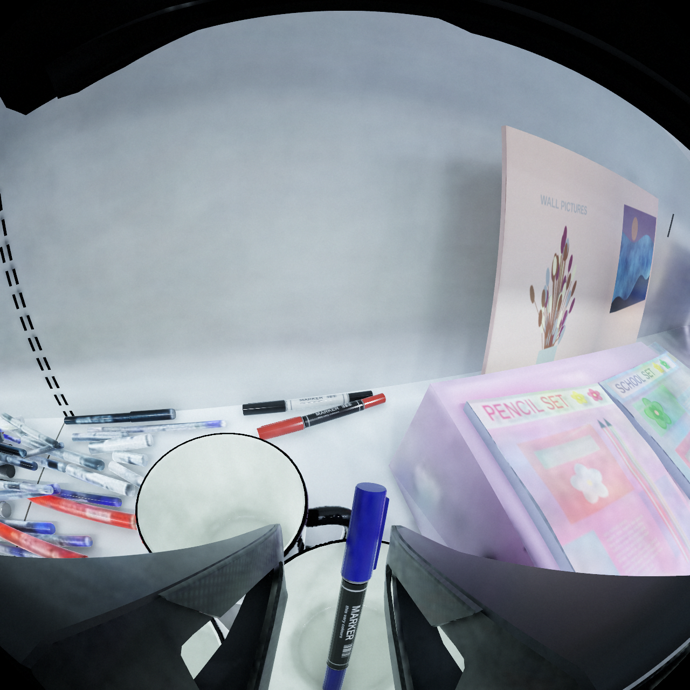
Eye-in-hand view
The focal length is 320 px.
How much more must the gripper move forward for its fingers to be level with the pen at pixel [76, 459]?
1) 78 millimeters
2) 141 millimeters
2) 141 millimeters

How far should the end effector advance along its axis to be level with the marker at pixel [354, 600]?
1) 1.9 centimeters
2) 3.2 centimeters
2) 3.2 centimeters

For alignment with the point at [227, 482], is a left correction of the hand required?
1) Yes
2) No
1) Yes

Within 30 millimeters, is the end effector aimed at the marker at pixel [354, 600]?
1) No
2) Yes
1) No

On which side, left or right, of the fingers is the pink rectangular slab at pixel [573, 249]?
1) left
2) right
2) right

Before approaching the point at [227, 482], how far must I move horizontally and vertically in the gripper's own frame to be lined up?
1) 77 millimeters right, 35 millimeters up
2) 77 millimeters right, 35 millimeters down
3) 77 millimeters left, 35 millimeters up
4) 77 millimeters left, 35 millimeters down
4) 77 millimeters left, 35 millimeters down

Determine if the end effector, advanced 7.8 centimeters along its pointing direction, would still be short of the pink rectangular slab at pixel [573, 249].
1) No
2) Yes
2) Yes

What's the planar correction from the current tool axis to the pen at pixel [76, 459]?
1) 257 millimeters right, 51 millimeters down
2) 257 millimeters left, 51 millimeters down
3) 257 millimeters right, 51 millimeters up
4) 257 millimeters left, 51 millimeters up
2) 257 millimeters left, 51 millimeters down

